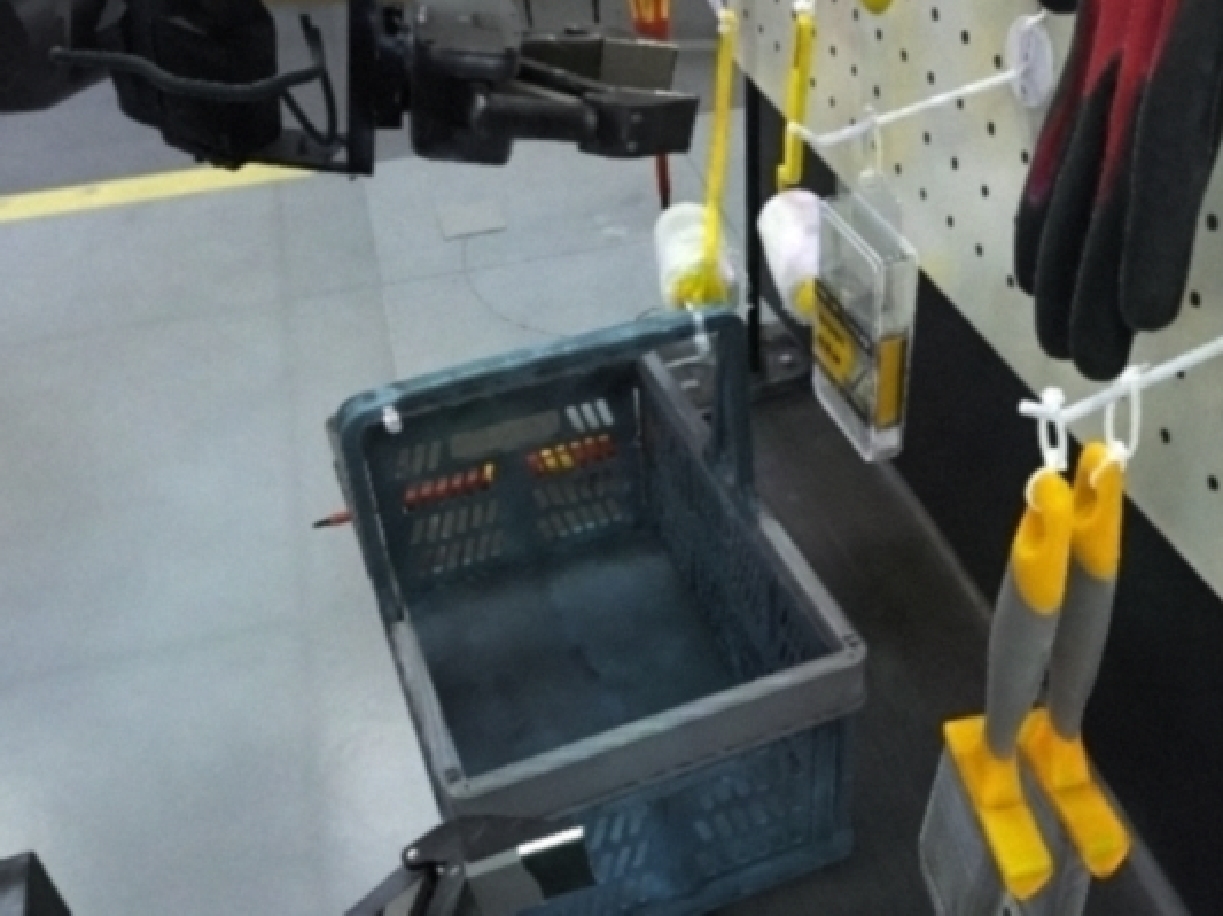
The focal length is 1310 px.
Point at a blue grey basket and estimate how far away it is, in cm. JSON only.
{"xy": [577, 653], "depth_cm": 80.8}
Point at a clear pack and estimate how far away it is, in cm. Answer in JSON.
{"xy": [847, 373], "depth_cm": 55.0}
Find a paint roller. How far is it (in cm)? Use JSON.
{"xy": [703, 244], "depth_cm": 68.4}
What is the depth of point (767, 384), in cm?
102.5
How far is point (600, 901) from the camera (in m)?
0.639
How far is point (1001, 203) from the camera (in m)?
0.555
